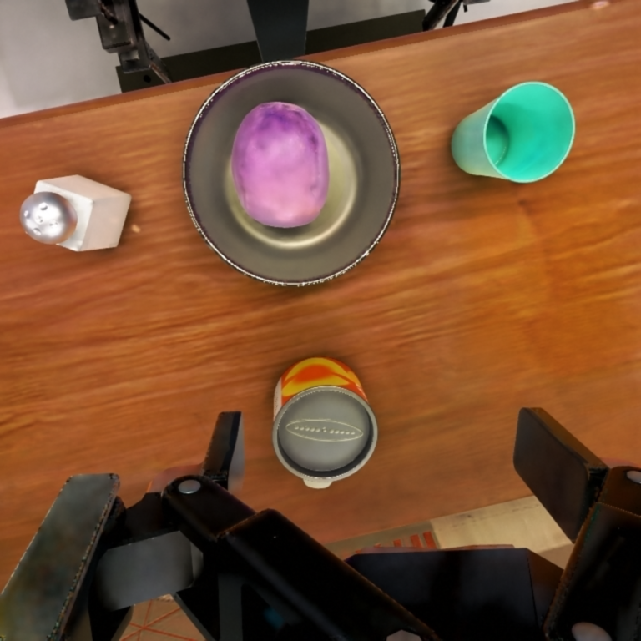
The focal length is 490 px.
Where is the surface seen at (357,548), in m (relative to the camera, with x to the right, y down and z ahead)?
(0.031, 0.192, 0.416)

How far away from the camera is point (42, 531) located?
0.283ft

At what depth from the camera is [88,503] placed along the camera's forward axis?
0.094m

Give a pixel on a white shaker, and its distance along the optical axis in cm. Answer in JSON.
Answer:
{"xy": [51, 210], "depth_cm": 23.7}

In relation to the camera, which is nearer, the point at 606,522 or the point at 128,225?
the point at 606,522

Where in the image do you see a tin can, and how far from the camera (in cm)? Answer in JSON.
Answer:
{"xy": [319, 365], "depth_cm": 33.1}

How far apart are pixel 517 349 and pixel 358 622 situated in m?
0.324

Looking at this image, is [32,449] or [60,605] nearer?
[60,605]

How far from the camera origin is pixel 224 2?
95.3 cm

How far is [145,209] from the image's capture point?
31.5cm

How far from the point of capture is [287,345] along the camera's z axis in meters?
0.346

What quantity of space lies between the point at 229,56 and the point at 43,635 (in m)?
1.032

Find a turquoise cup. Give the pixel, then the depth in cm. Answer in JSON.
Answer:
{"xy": [507, 148], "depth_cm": 32.1}

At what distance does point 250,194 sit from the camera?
26.7 cm

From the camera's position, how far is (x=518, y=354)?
1.188ft

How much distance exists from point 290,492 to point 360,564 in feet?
0.997

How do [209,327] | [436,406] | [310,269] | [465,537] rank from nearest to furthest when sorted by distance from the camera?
1. [310,269]
2. [209,327]
3. [436,406]
4. [465,537]

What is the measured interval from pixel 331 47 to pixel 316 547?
1021 millimetres

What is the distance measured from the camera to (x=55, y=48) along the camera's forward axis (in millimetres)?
950

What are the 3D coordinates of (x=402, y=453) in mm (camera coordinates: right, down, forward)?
(63, 101, 376)
